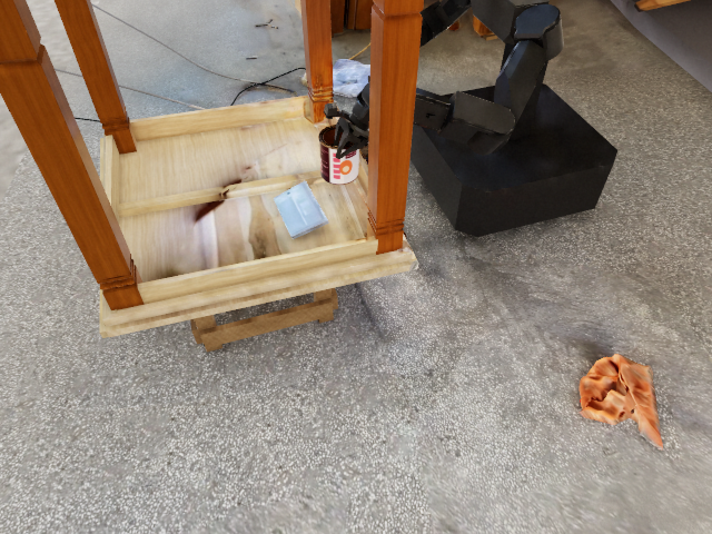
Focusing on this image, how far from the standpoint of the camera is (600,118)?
2.484 m

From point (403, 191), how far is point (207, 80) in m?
1.923

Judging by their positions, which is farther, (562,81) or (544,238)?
(562,81)

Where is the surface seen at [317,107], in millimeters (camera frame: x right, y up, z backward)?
(-126, 525, -1761)

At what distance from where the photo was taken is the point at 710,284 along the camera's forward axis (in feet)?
5.926

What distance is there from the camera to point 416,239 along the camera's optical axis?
1980 mm

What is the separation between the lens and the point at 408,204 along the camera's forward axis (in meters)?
2.113

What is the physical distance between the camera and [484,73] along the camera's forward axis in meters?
2.781

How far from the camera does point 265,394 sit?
156.3cm

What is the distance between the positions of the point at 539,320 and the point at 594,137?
2.446 feet

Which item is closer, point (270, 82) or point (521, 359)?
point (521, 359)

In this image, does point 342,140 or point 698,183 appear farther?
point 698,183

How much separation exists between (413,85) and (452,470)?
3.166 feet

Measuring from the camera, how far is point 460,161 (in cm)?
187.2

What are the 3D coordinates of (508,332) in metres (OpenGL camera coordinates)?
(0.485, -0.206, -1.697)

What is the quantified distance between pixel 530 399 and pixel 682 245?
2.991 feet

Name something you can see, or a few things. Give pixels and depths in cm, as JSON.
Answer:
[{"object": "orange rag", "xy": [603, 387], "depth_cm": 154.5}, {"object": "wooden structure", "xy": [326, 304], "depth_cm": 164.1}, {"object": "translucent plastic case", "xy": [304, 211], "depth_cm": 146.3}]

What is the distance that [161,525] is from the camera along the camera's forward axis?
4.336 feet
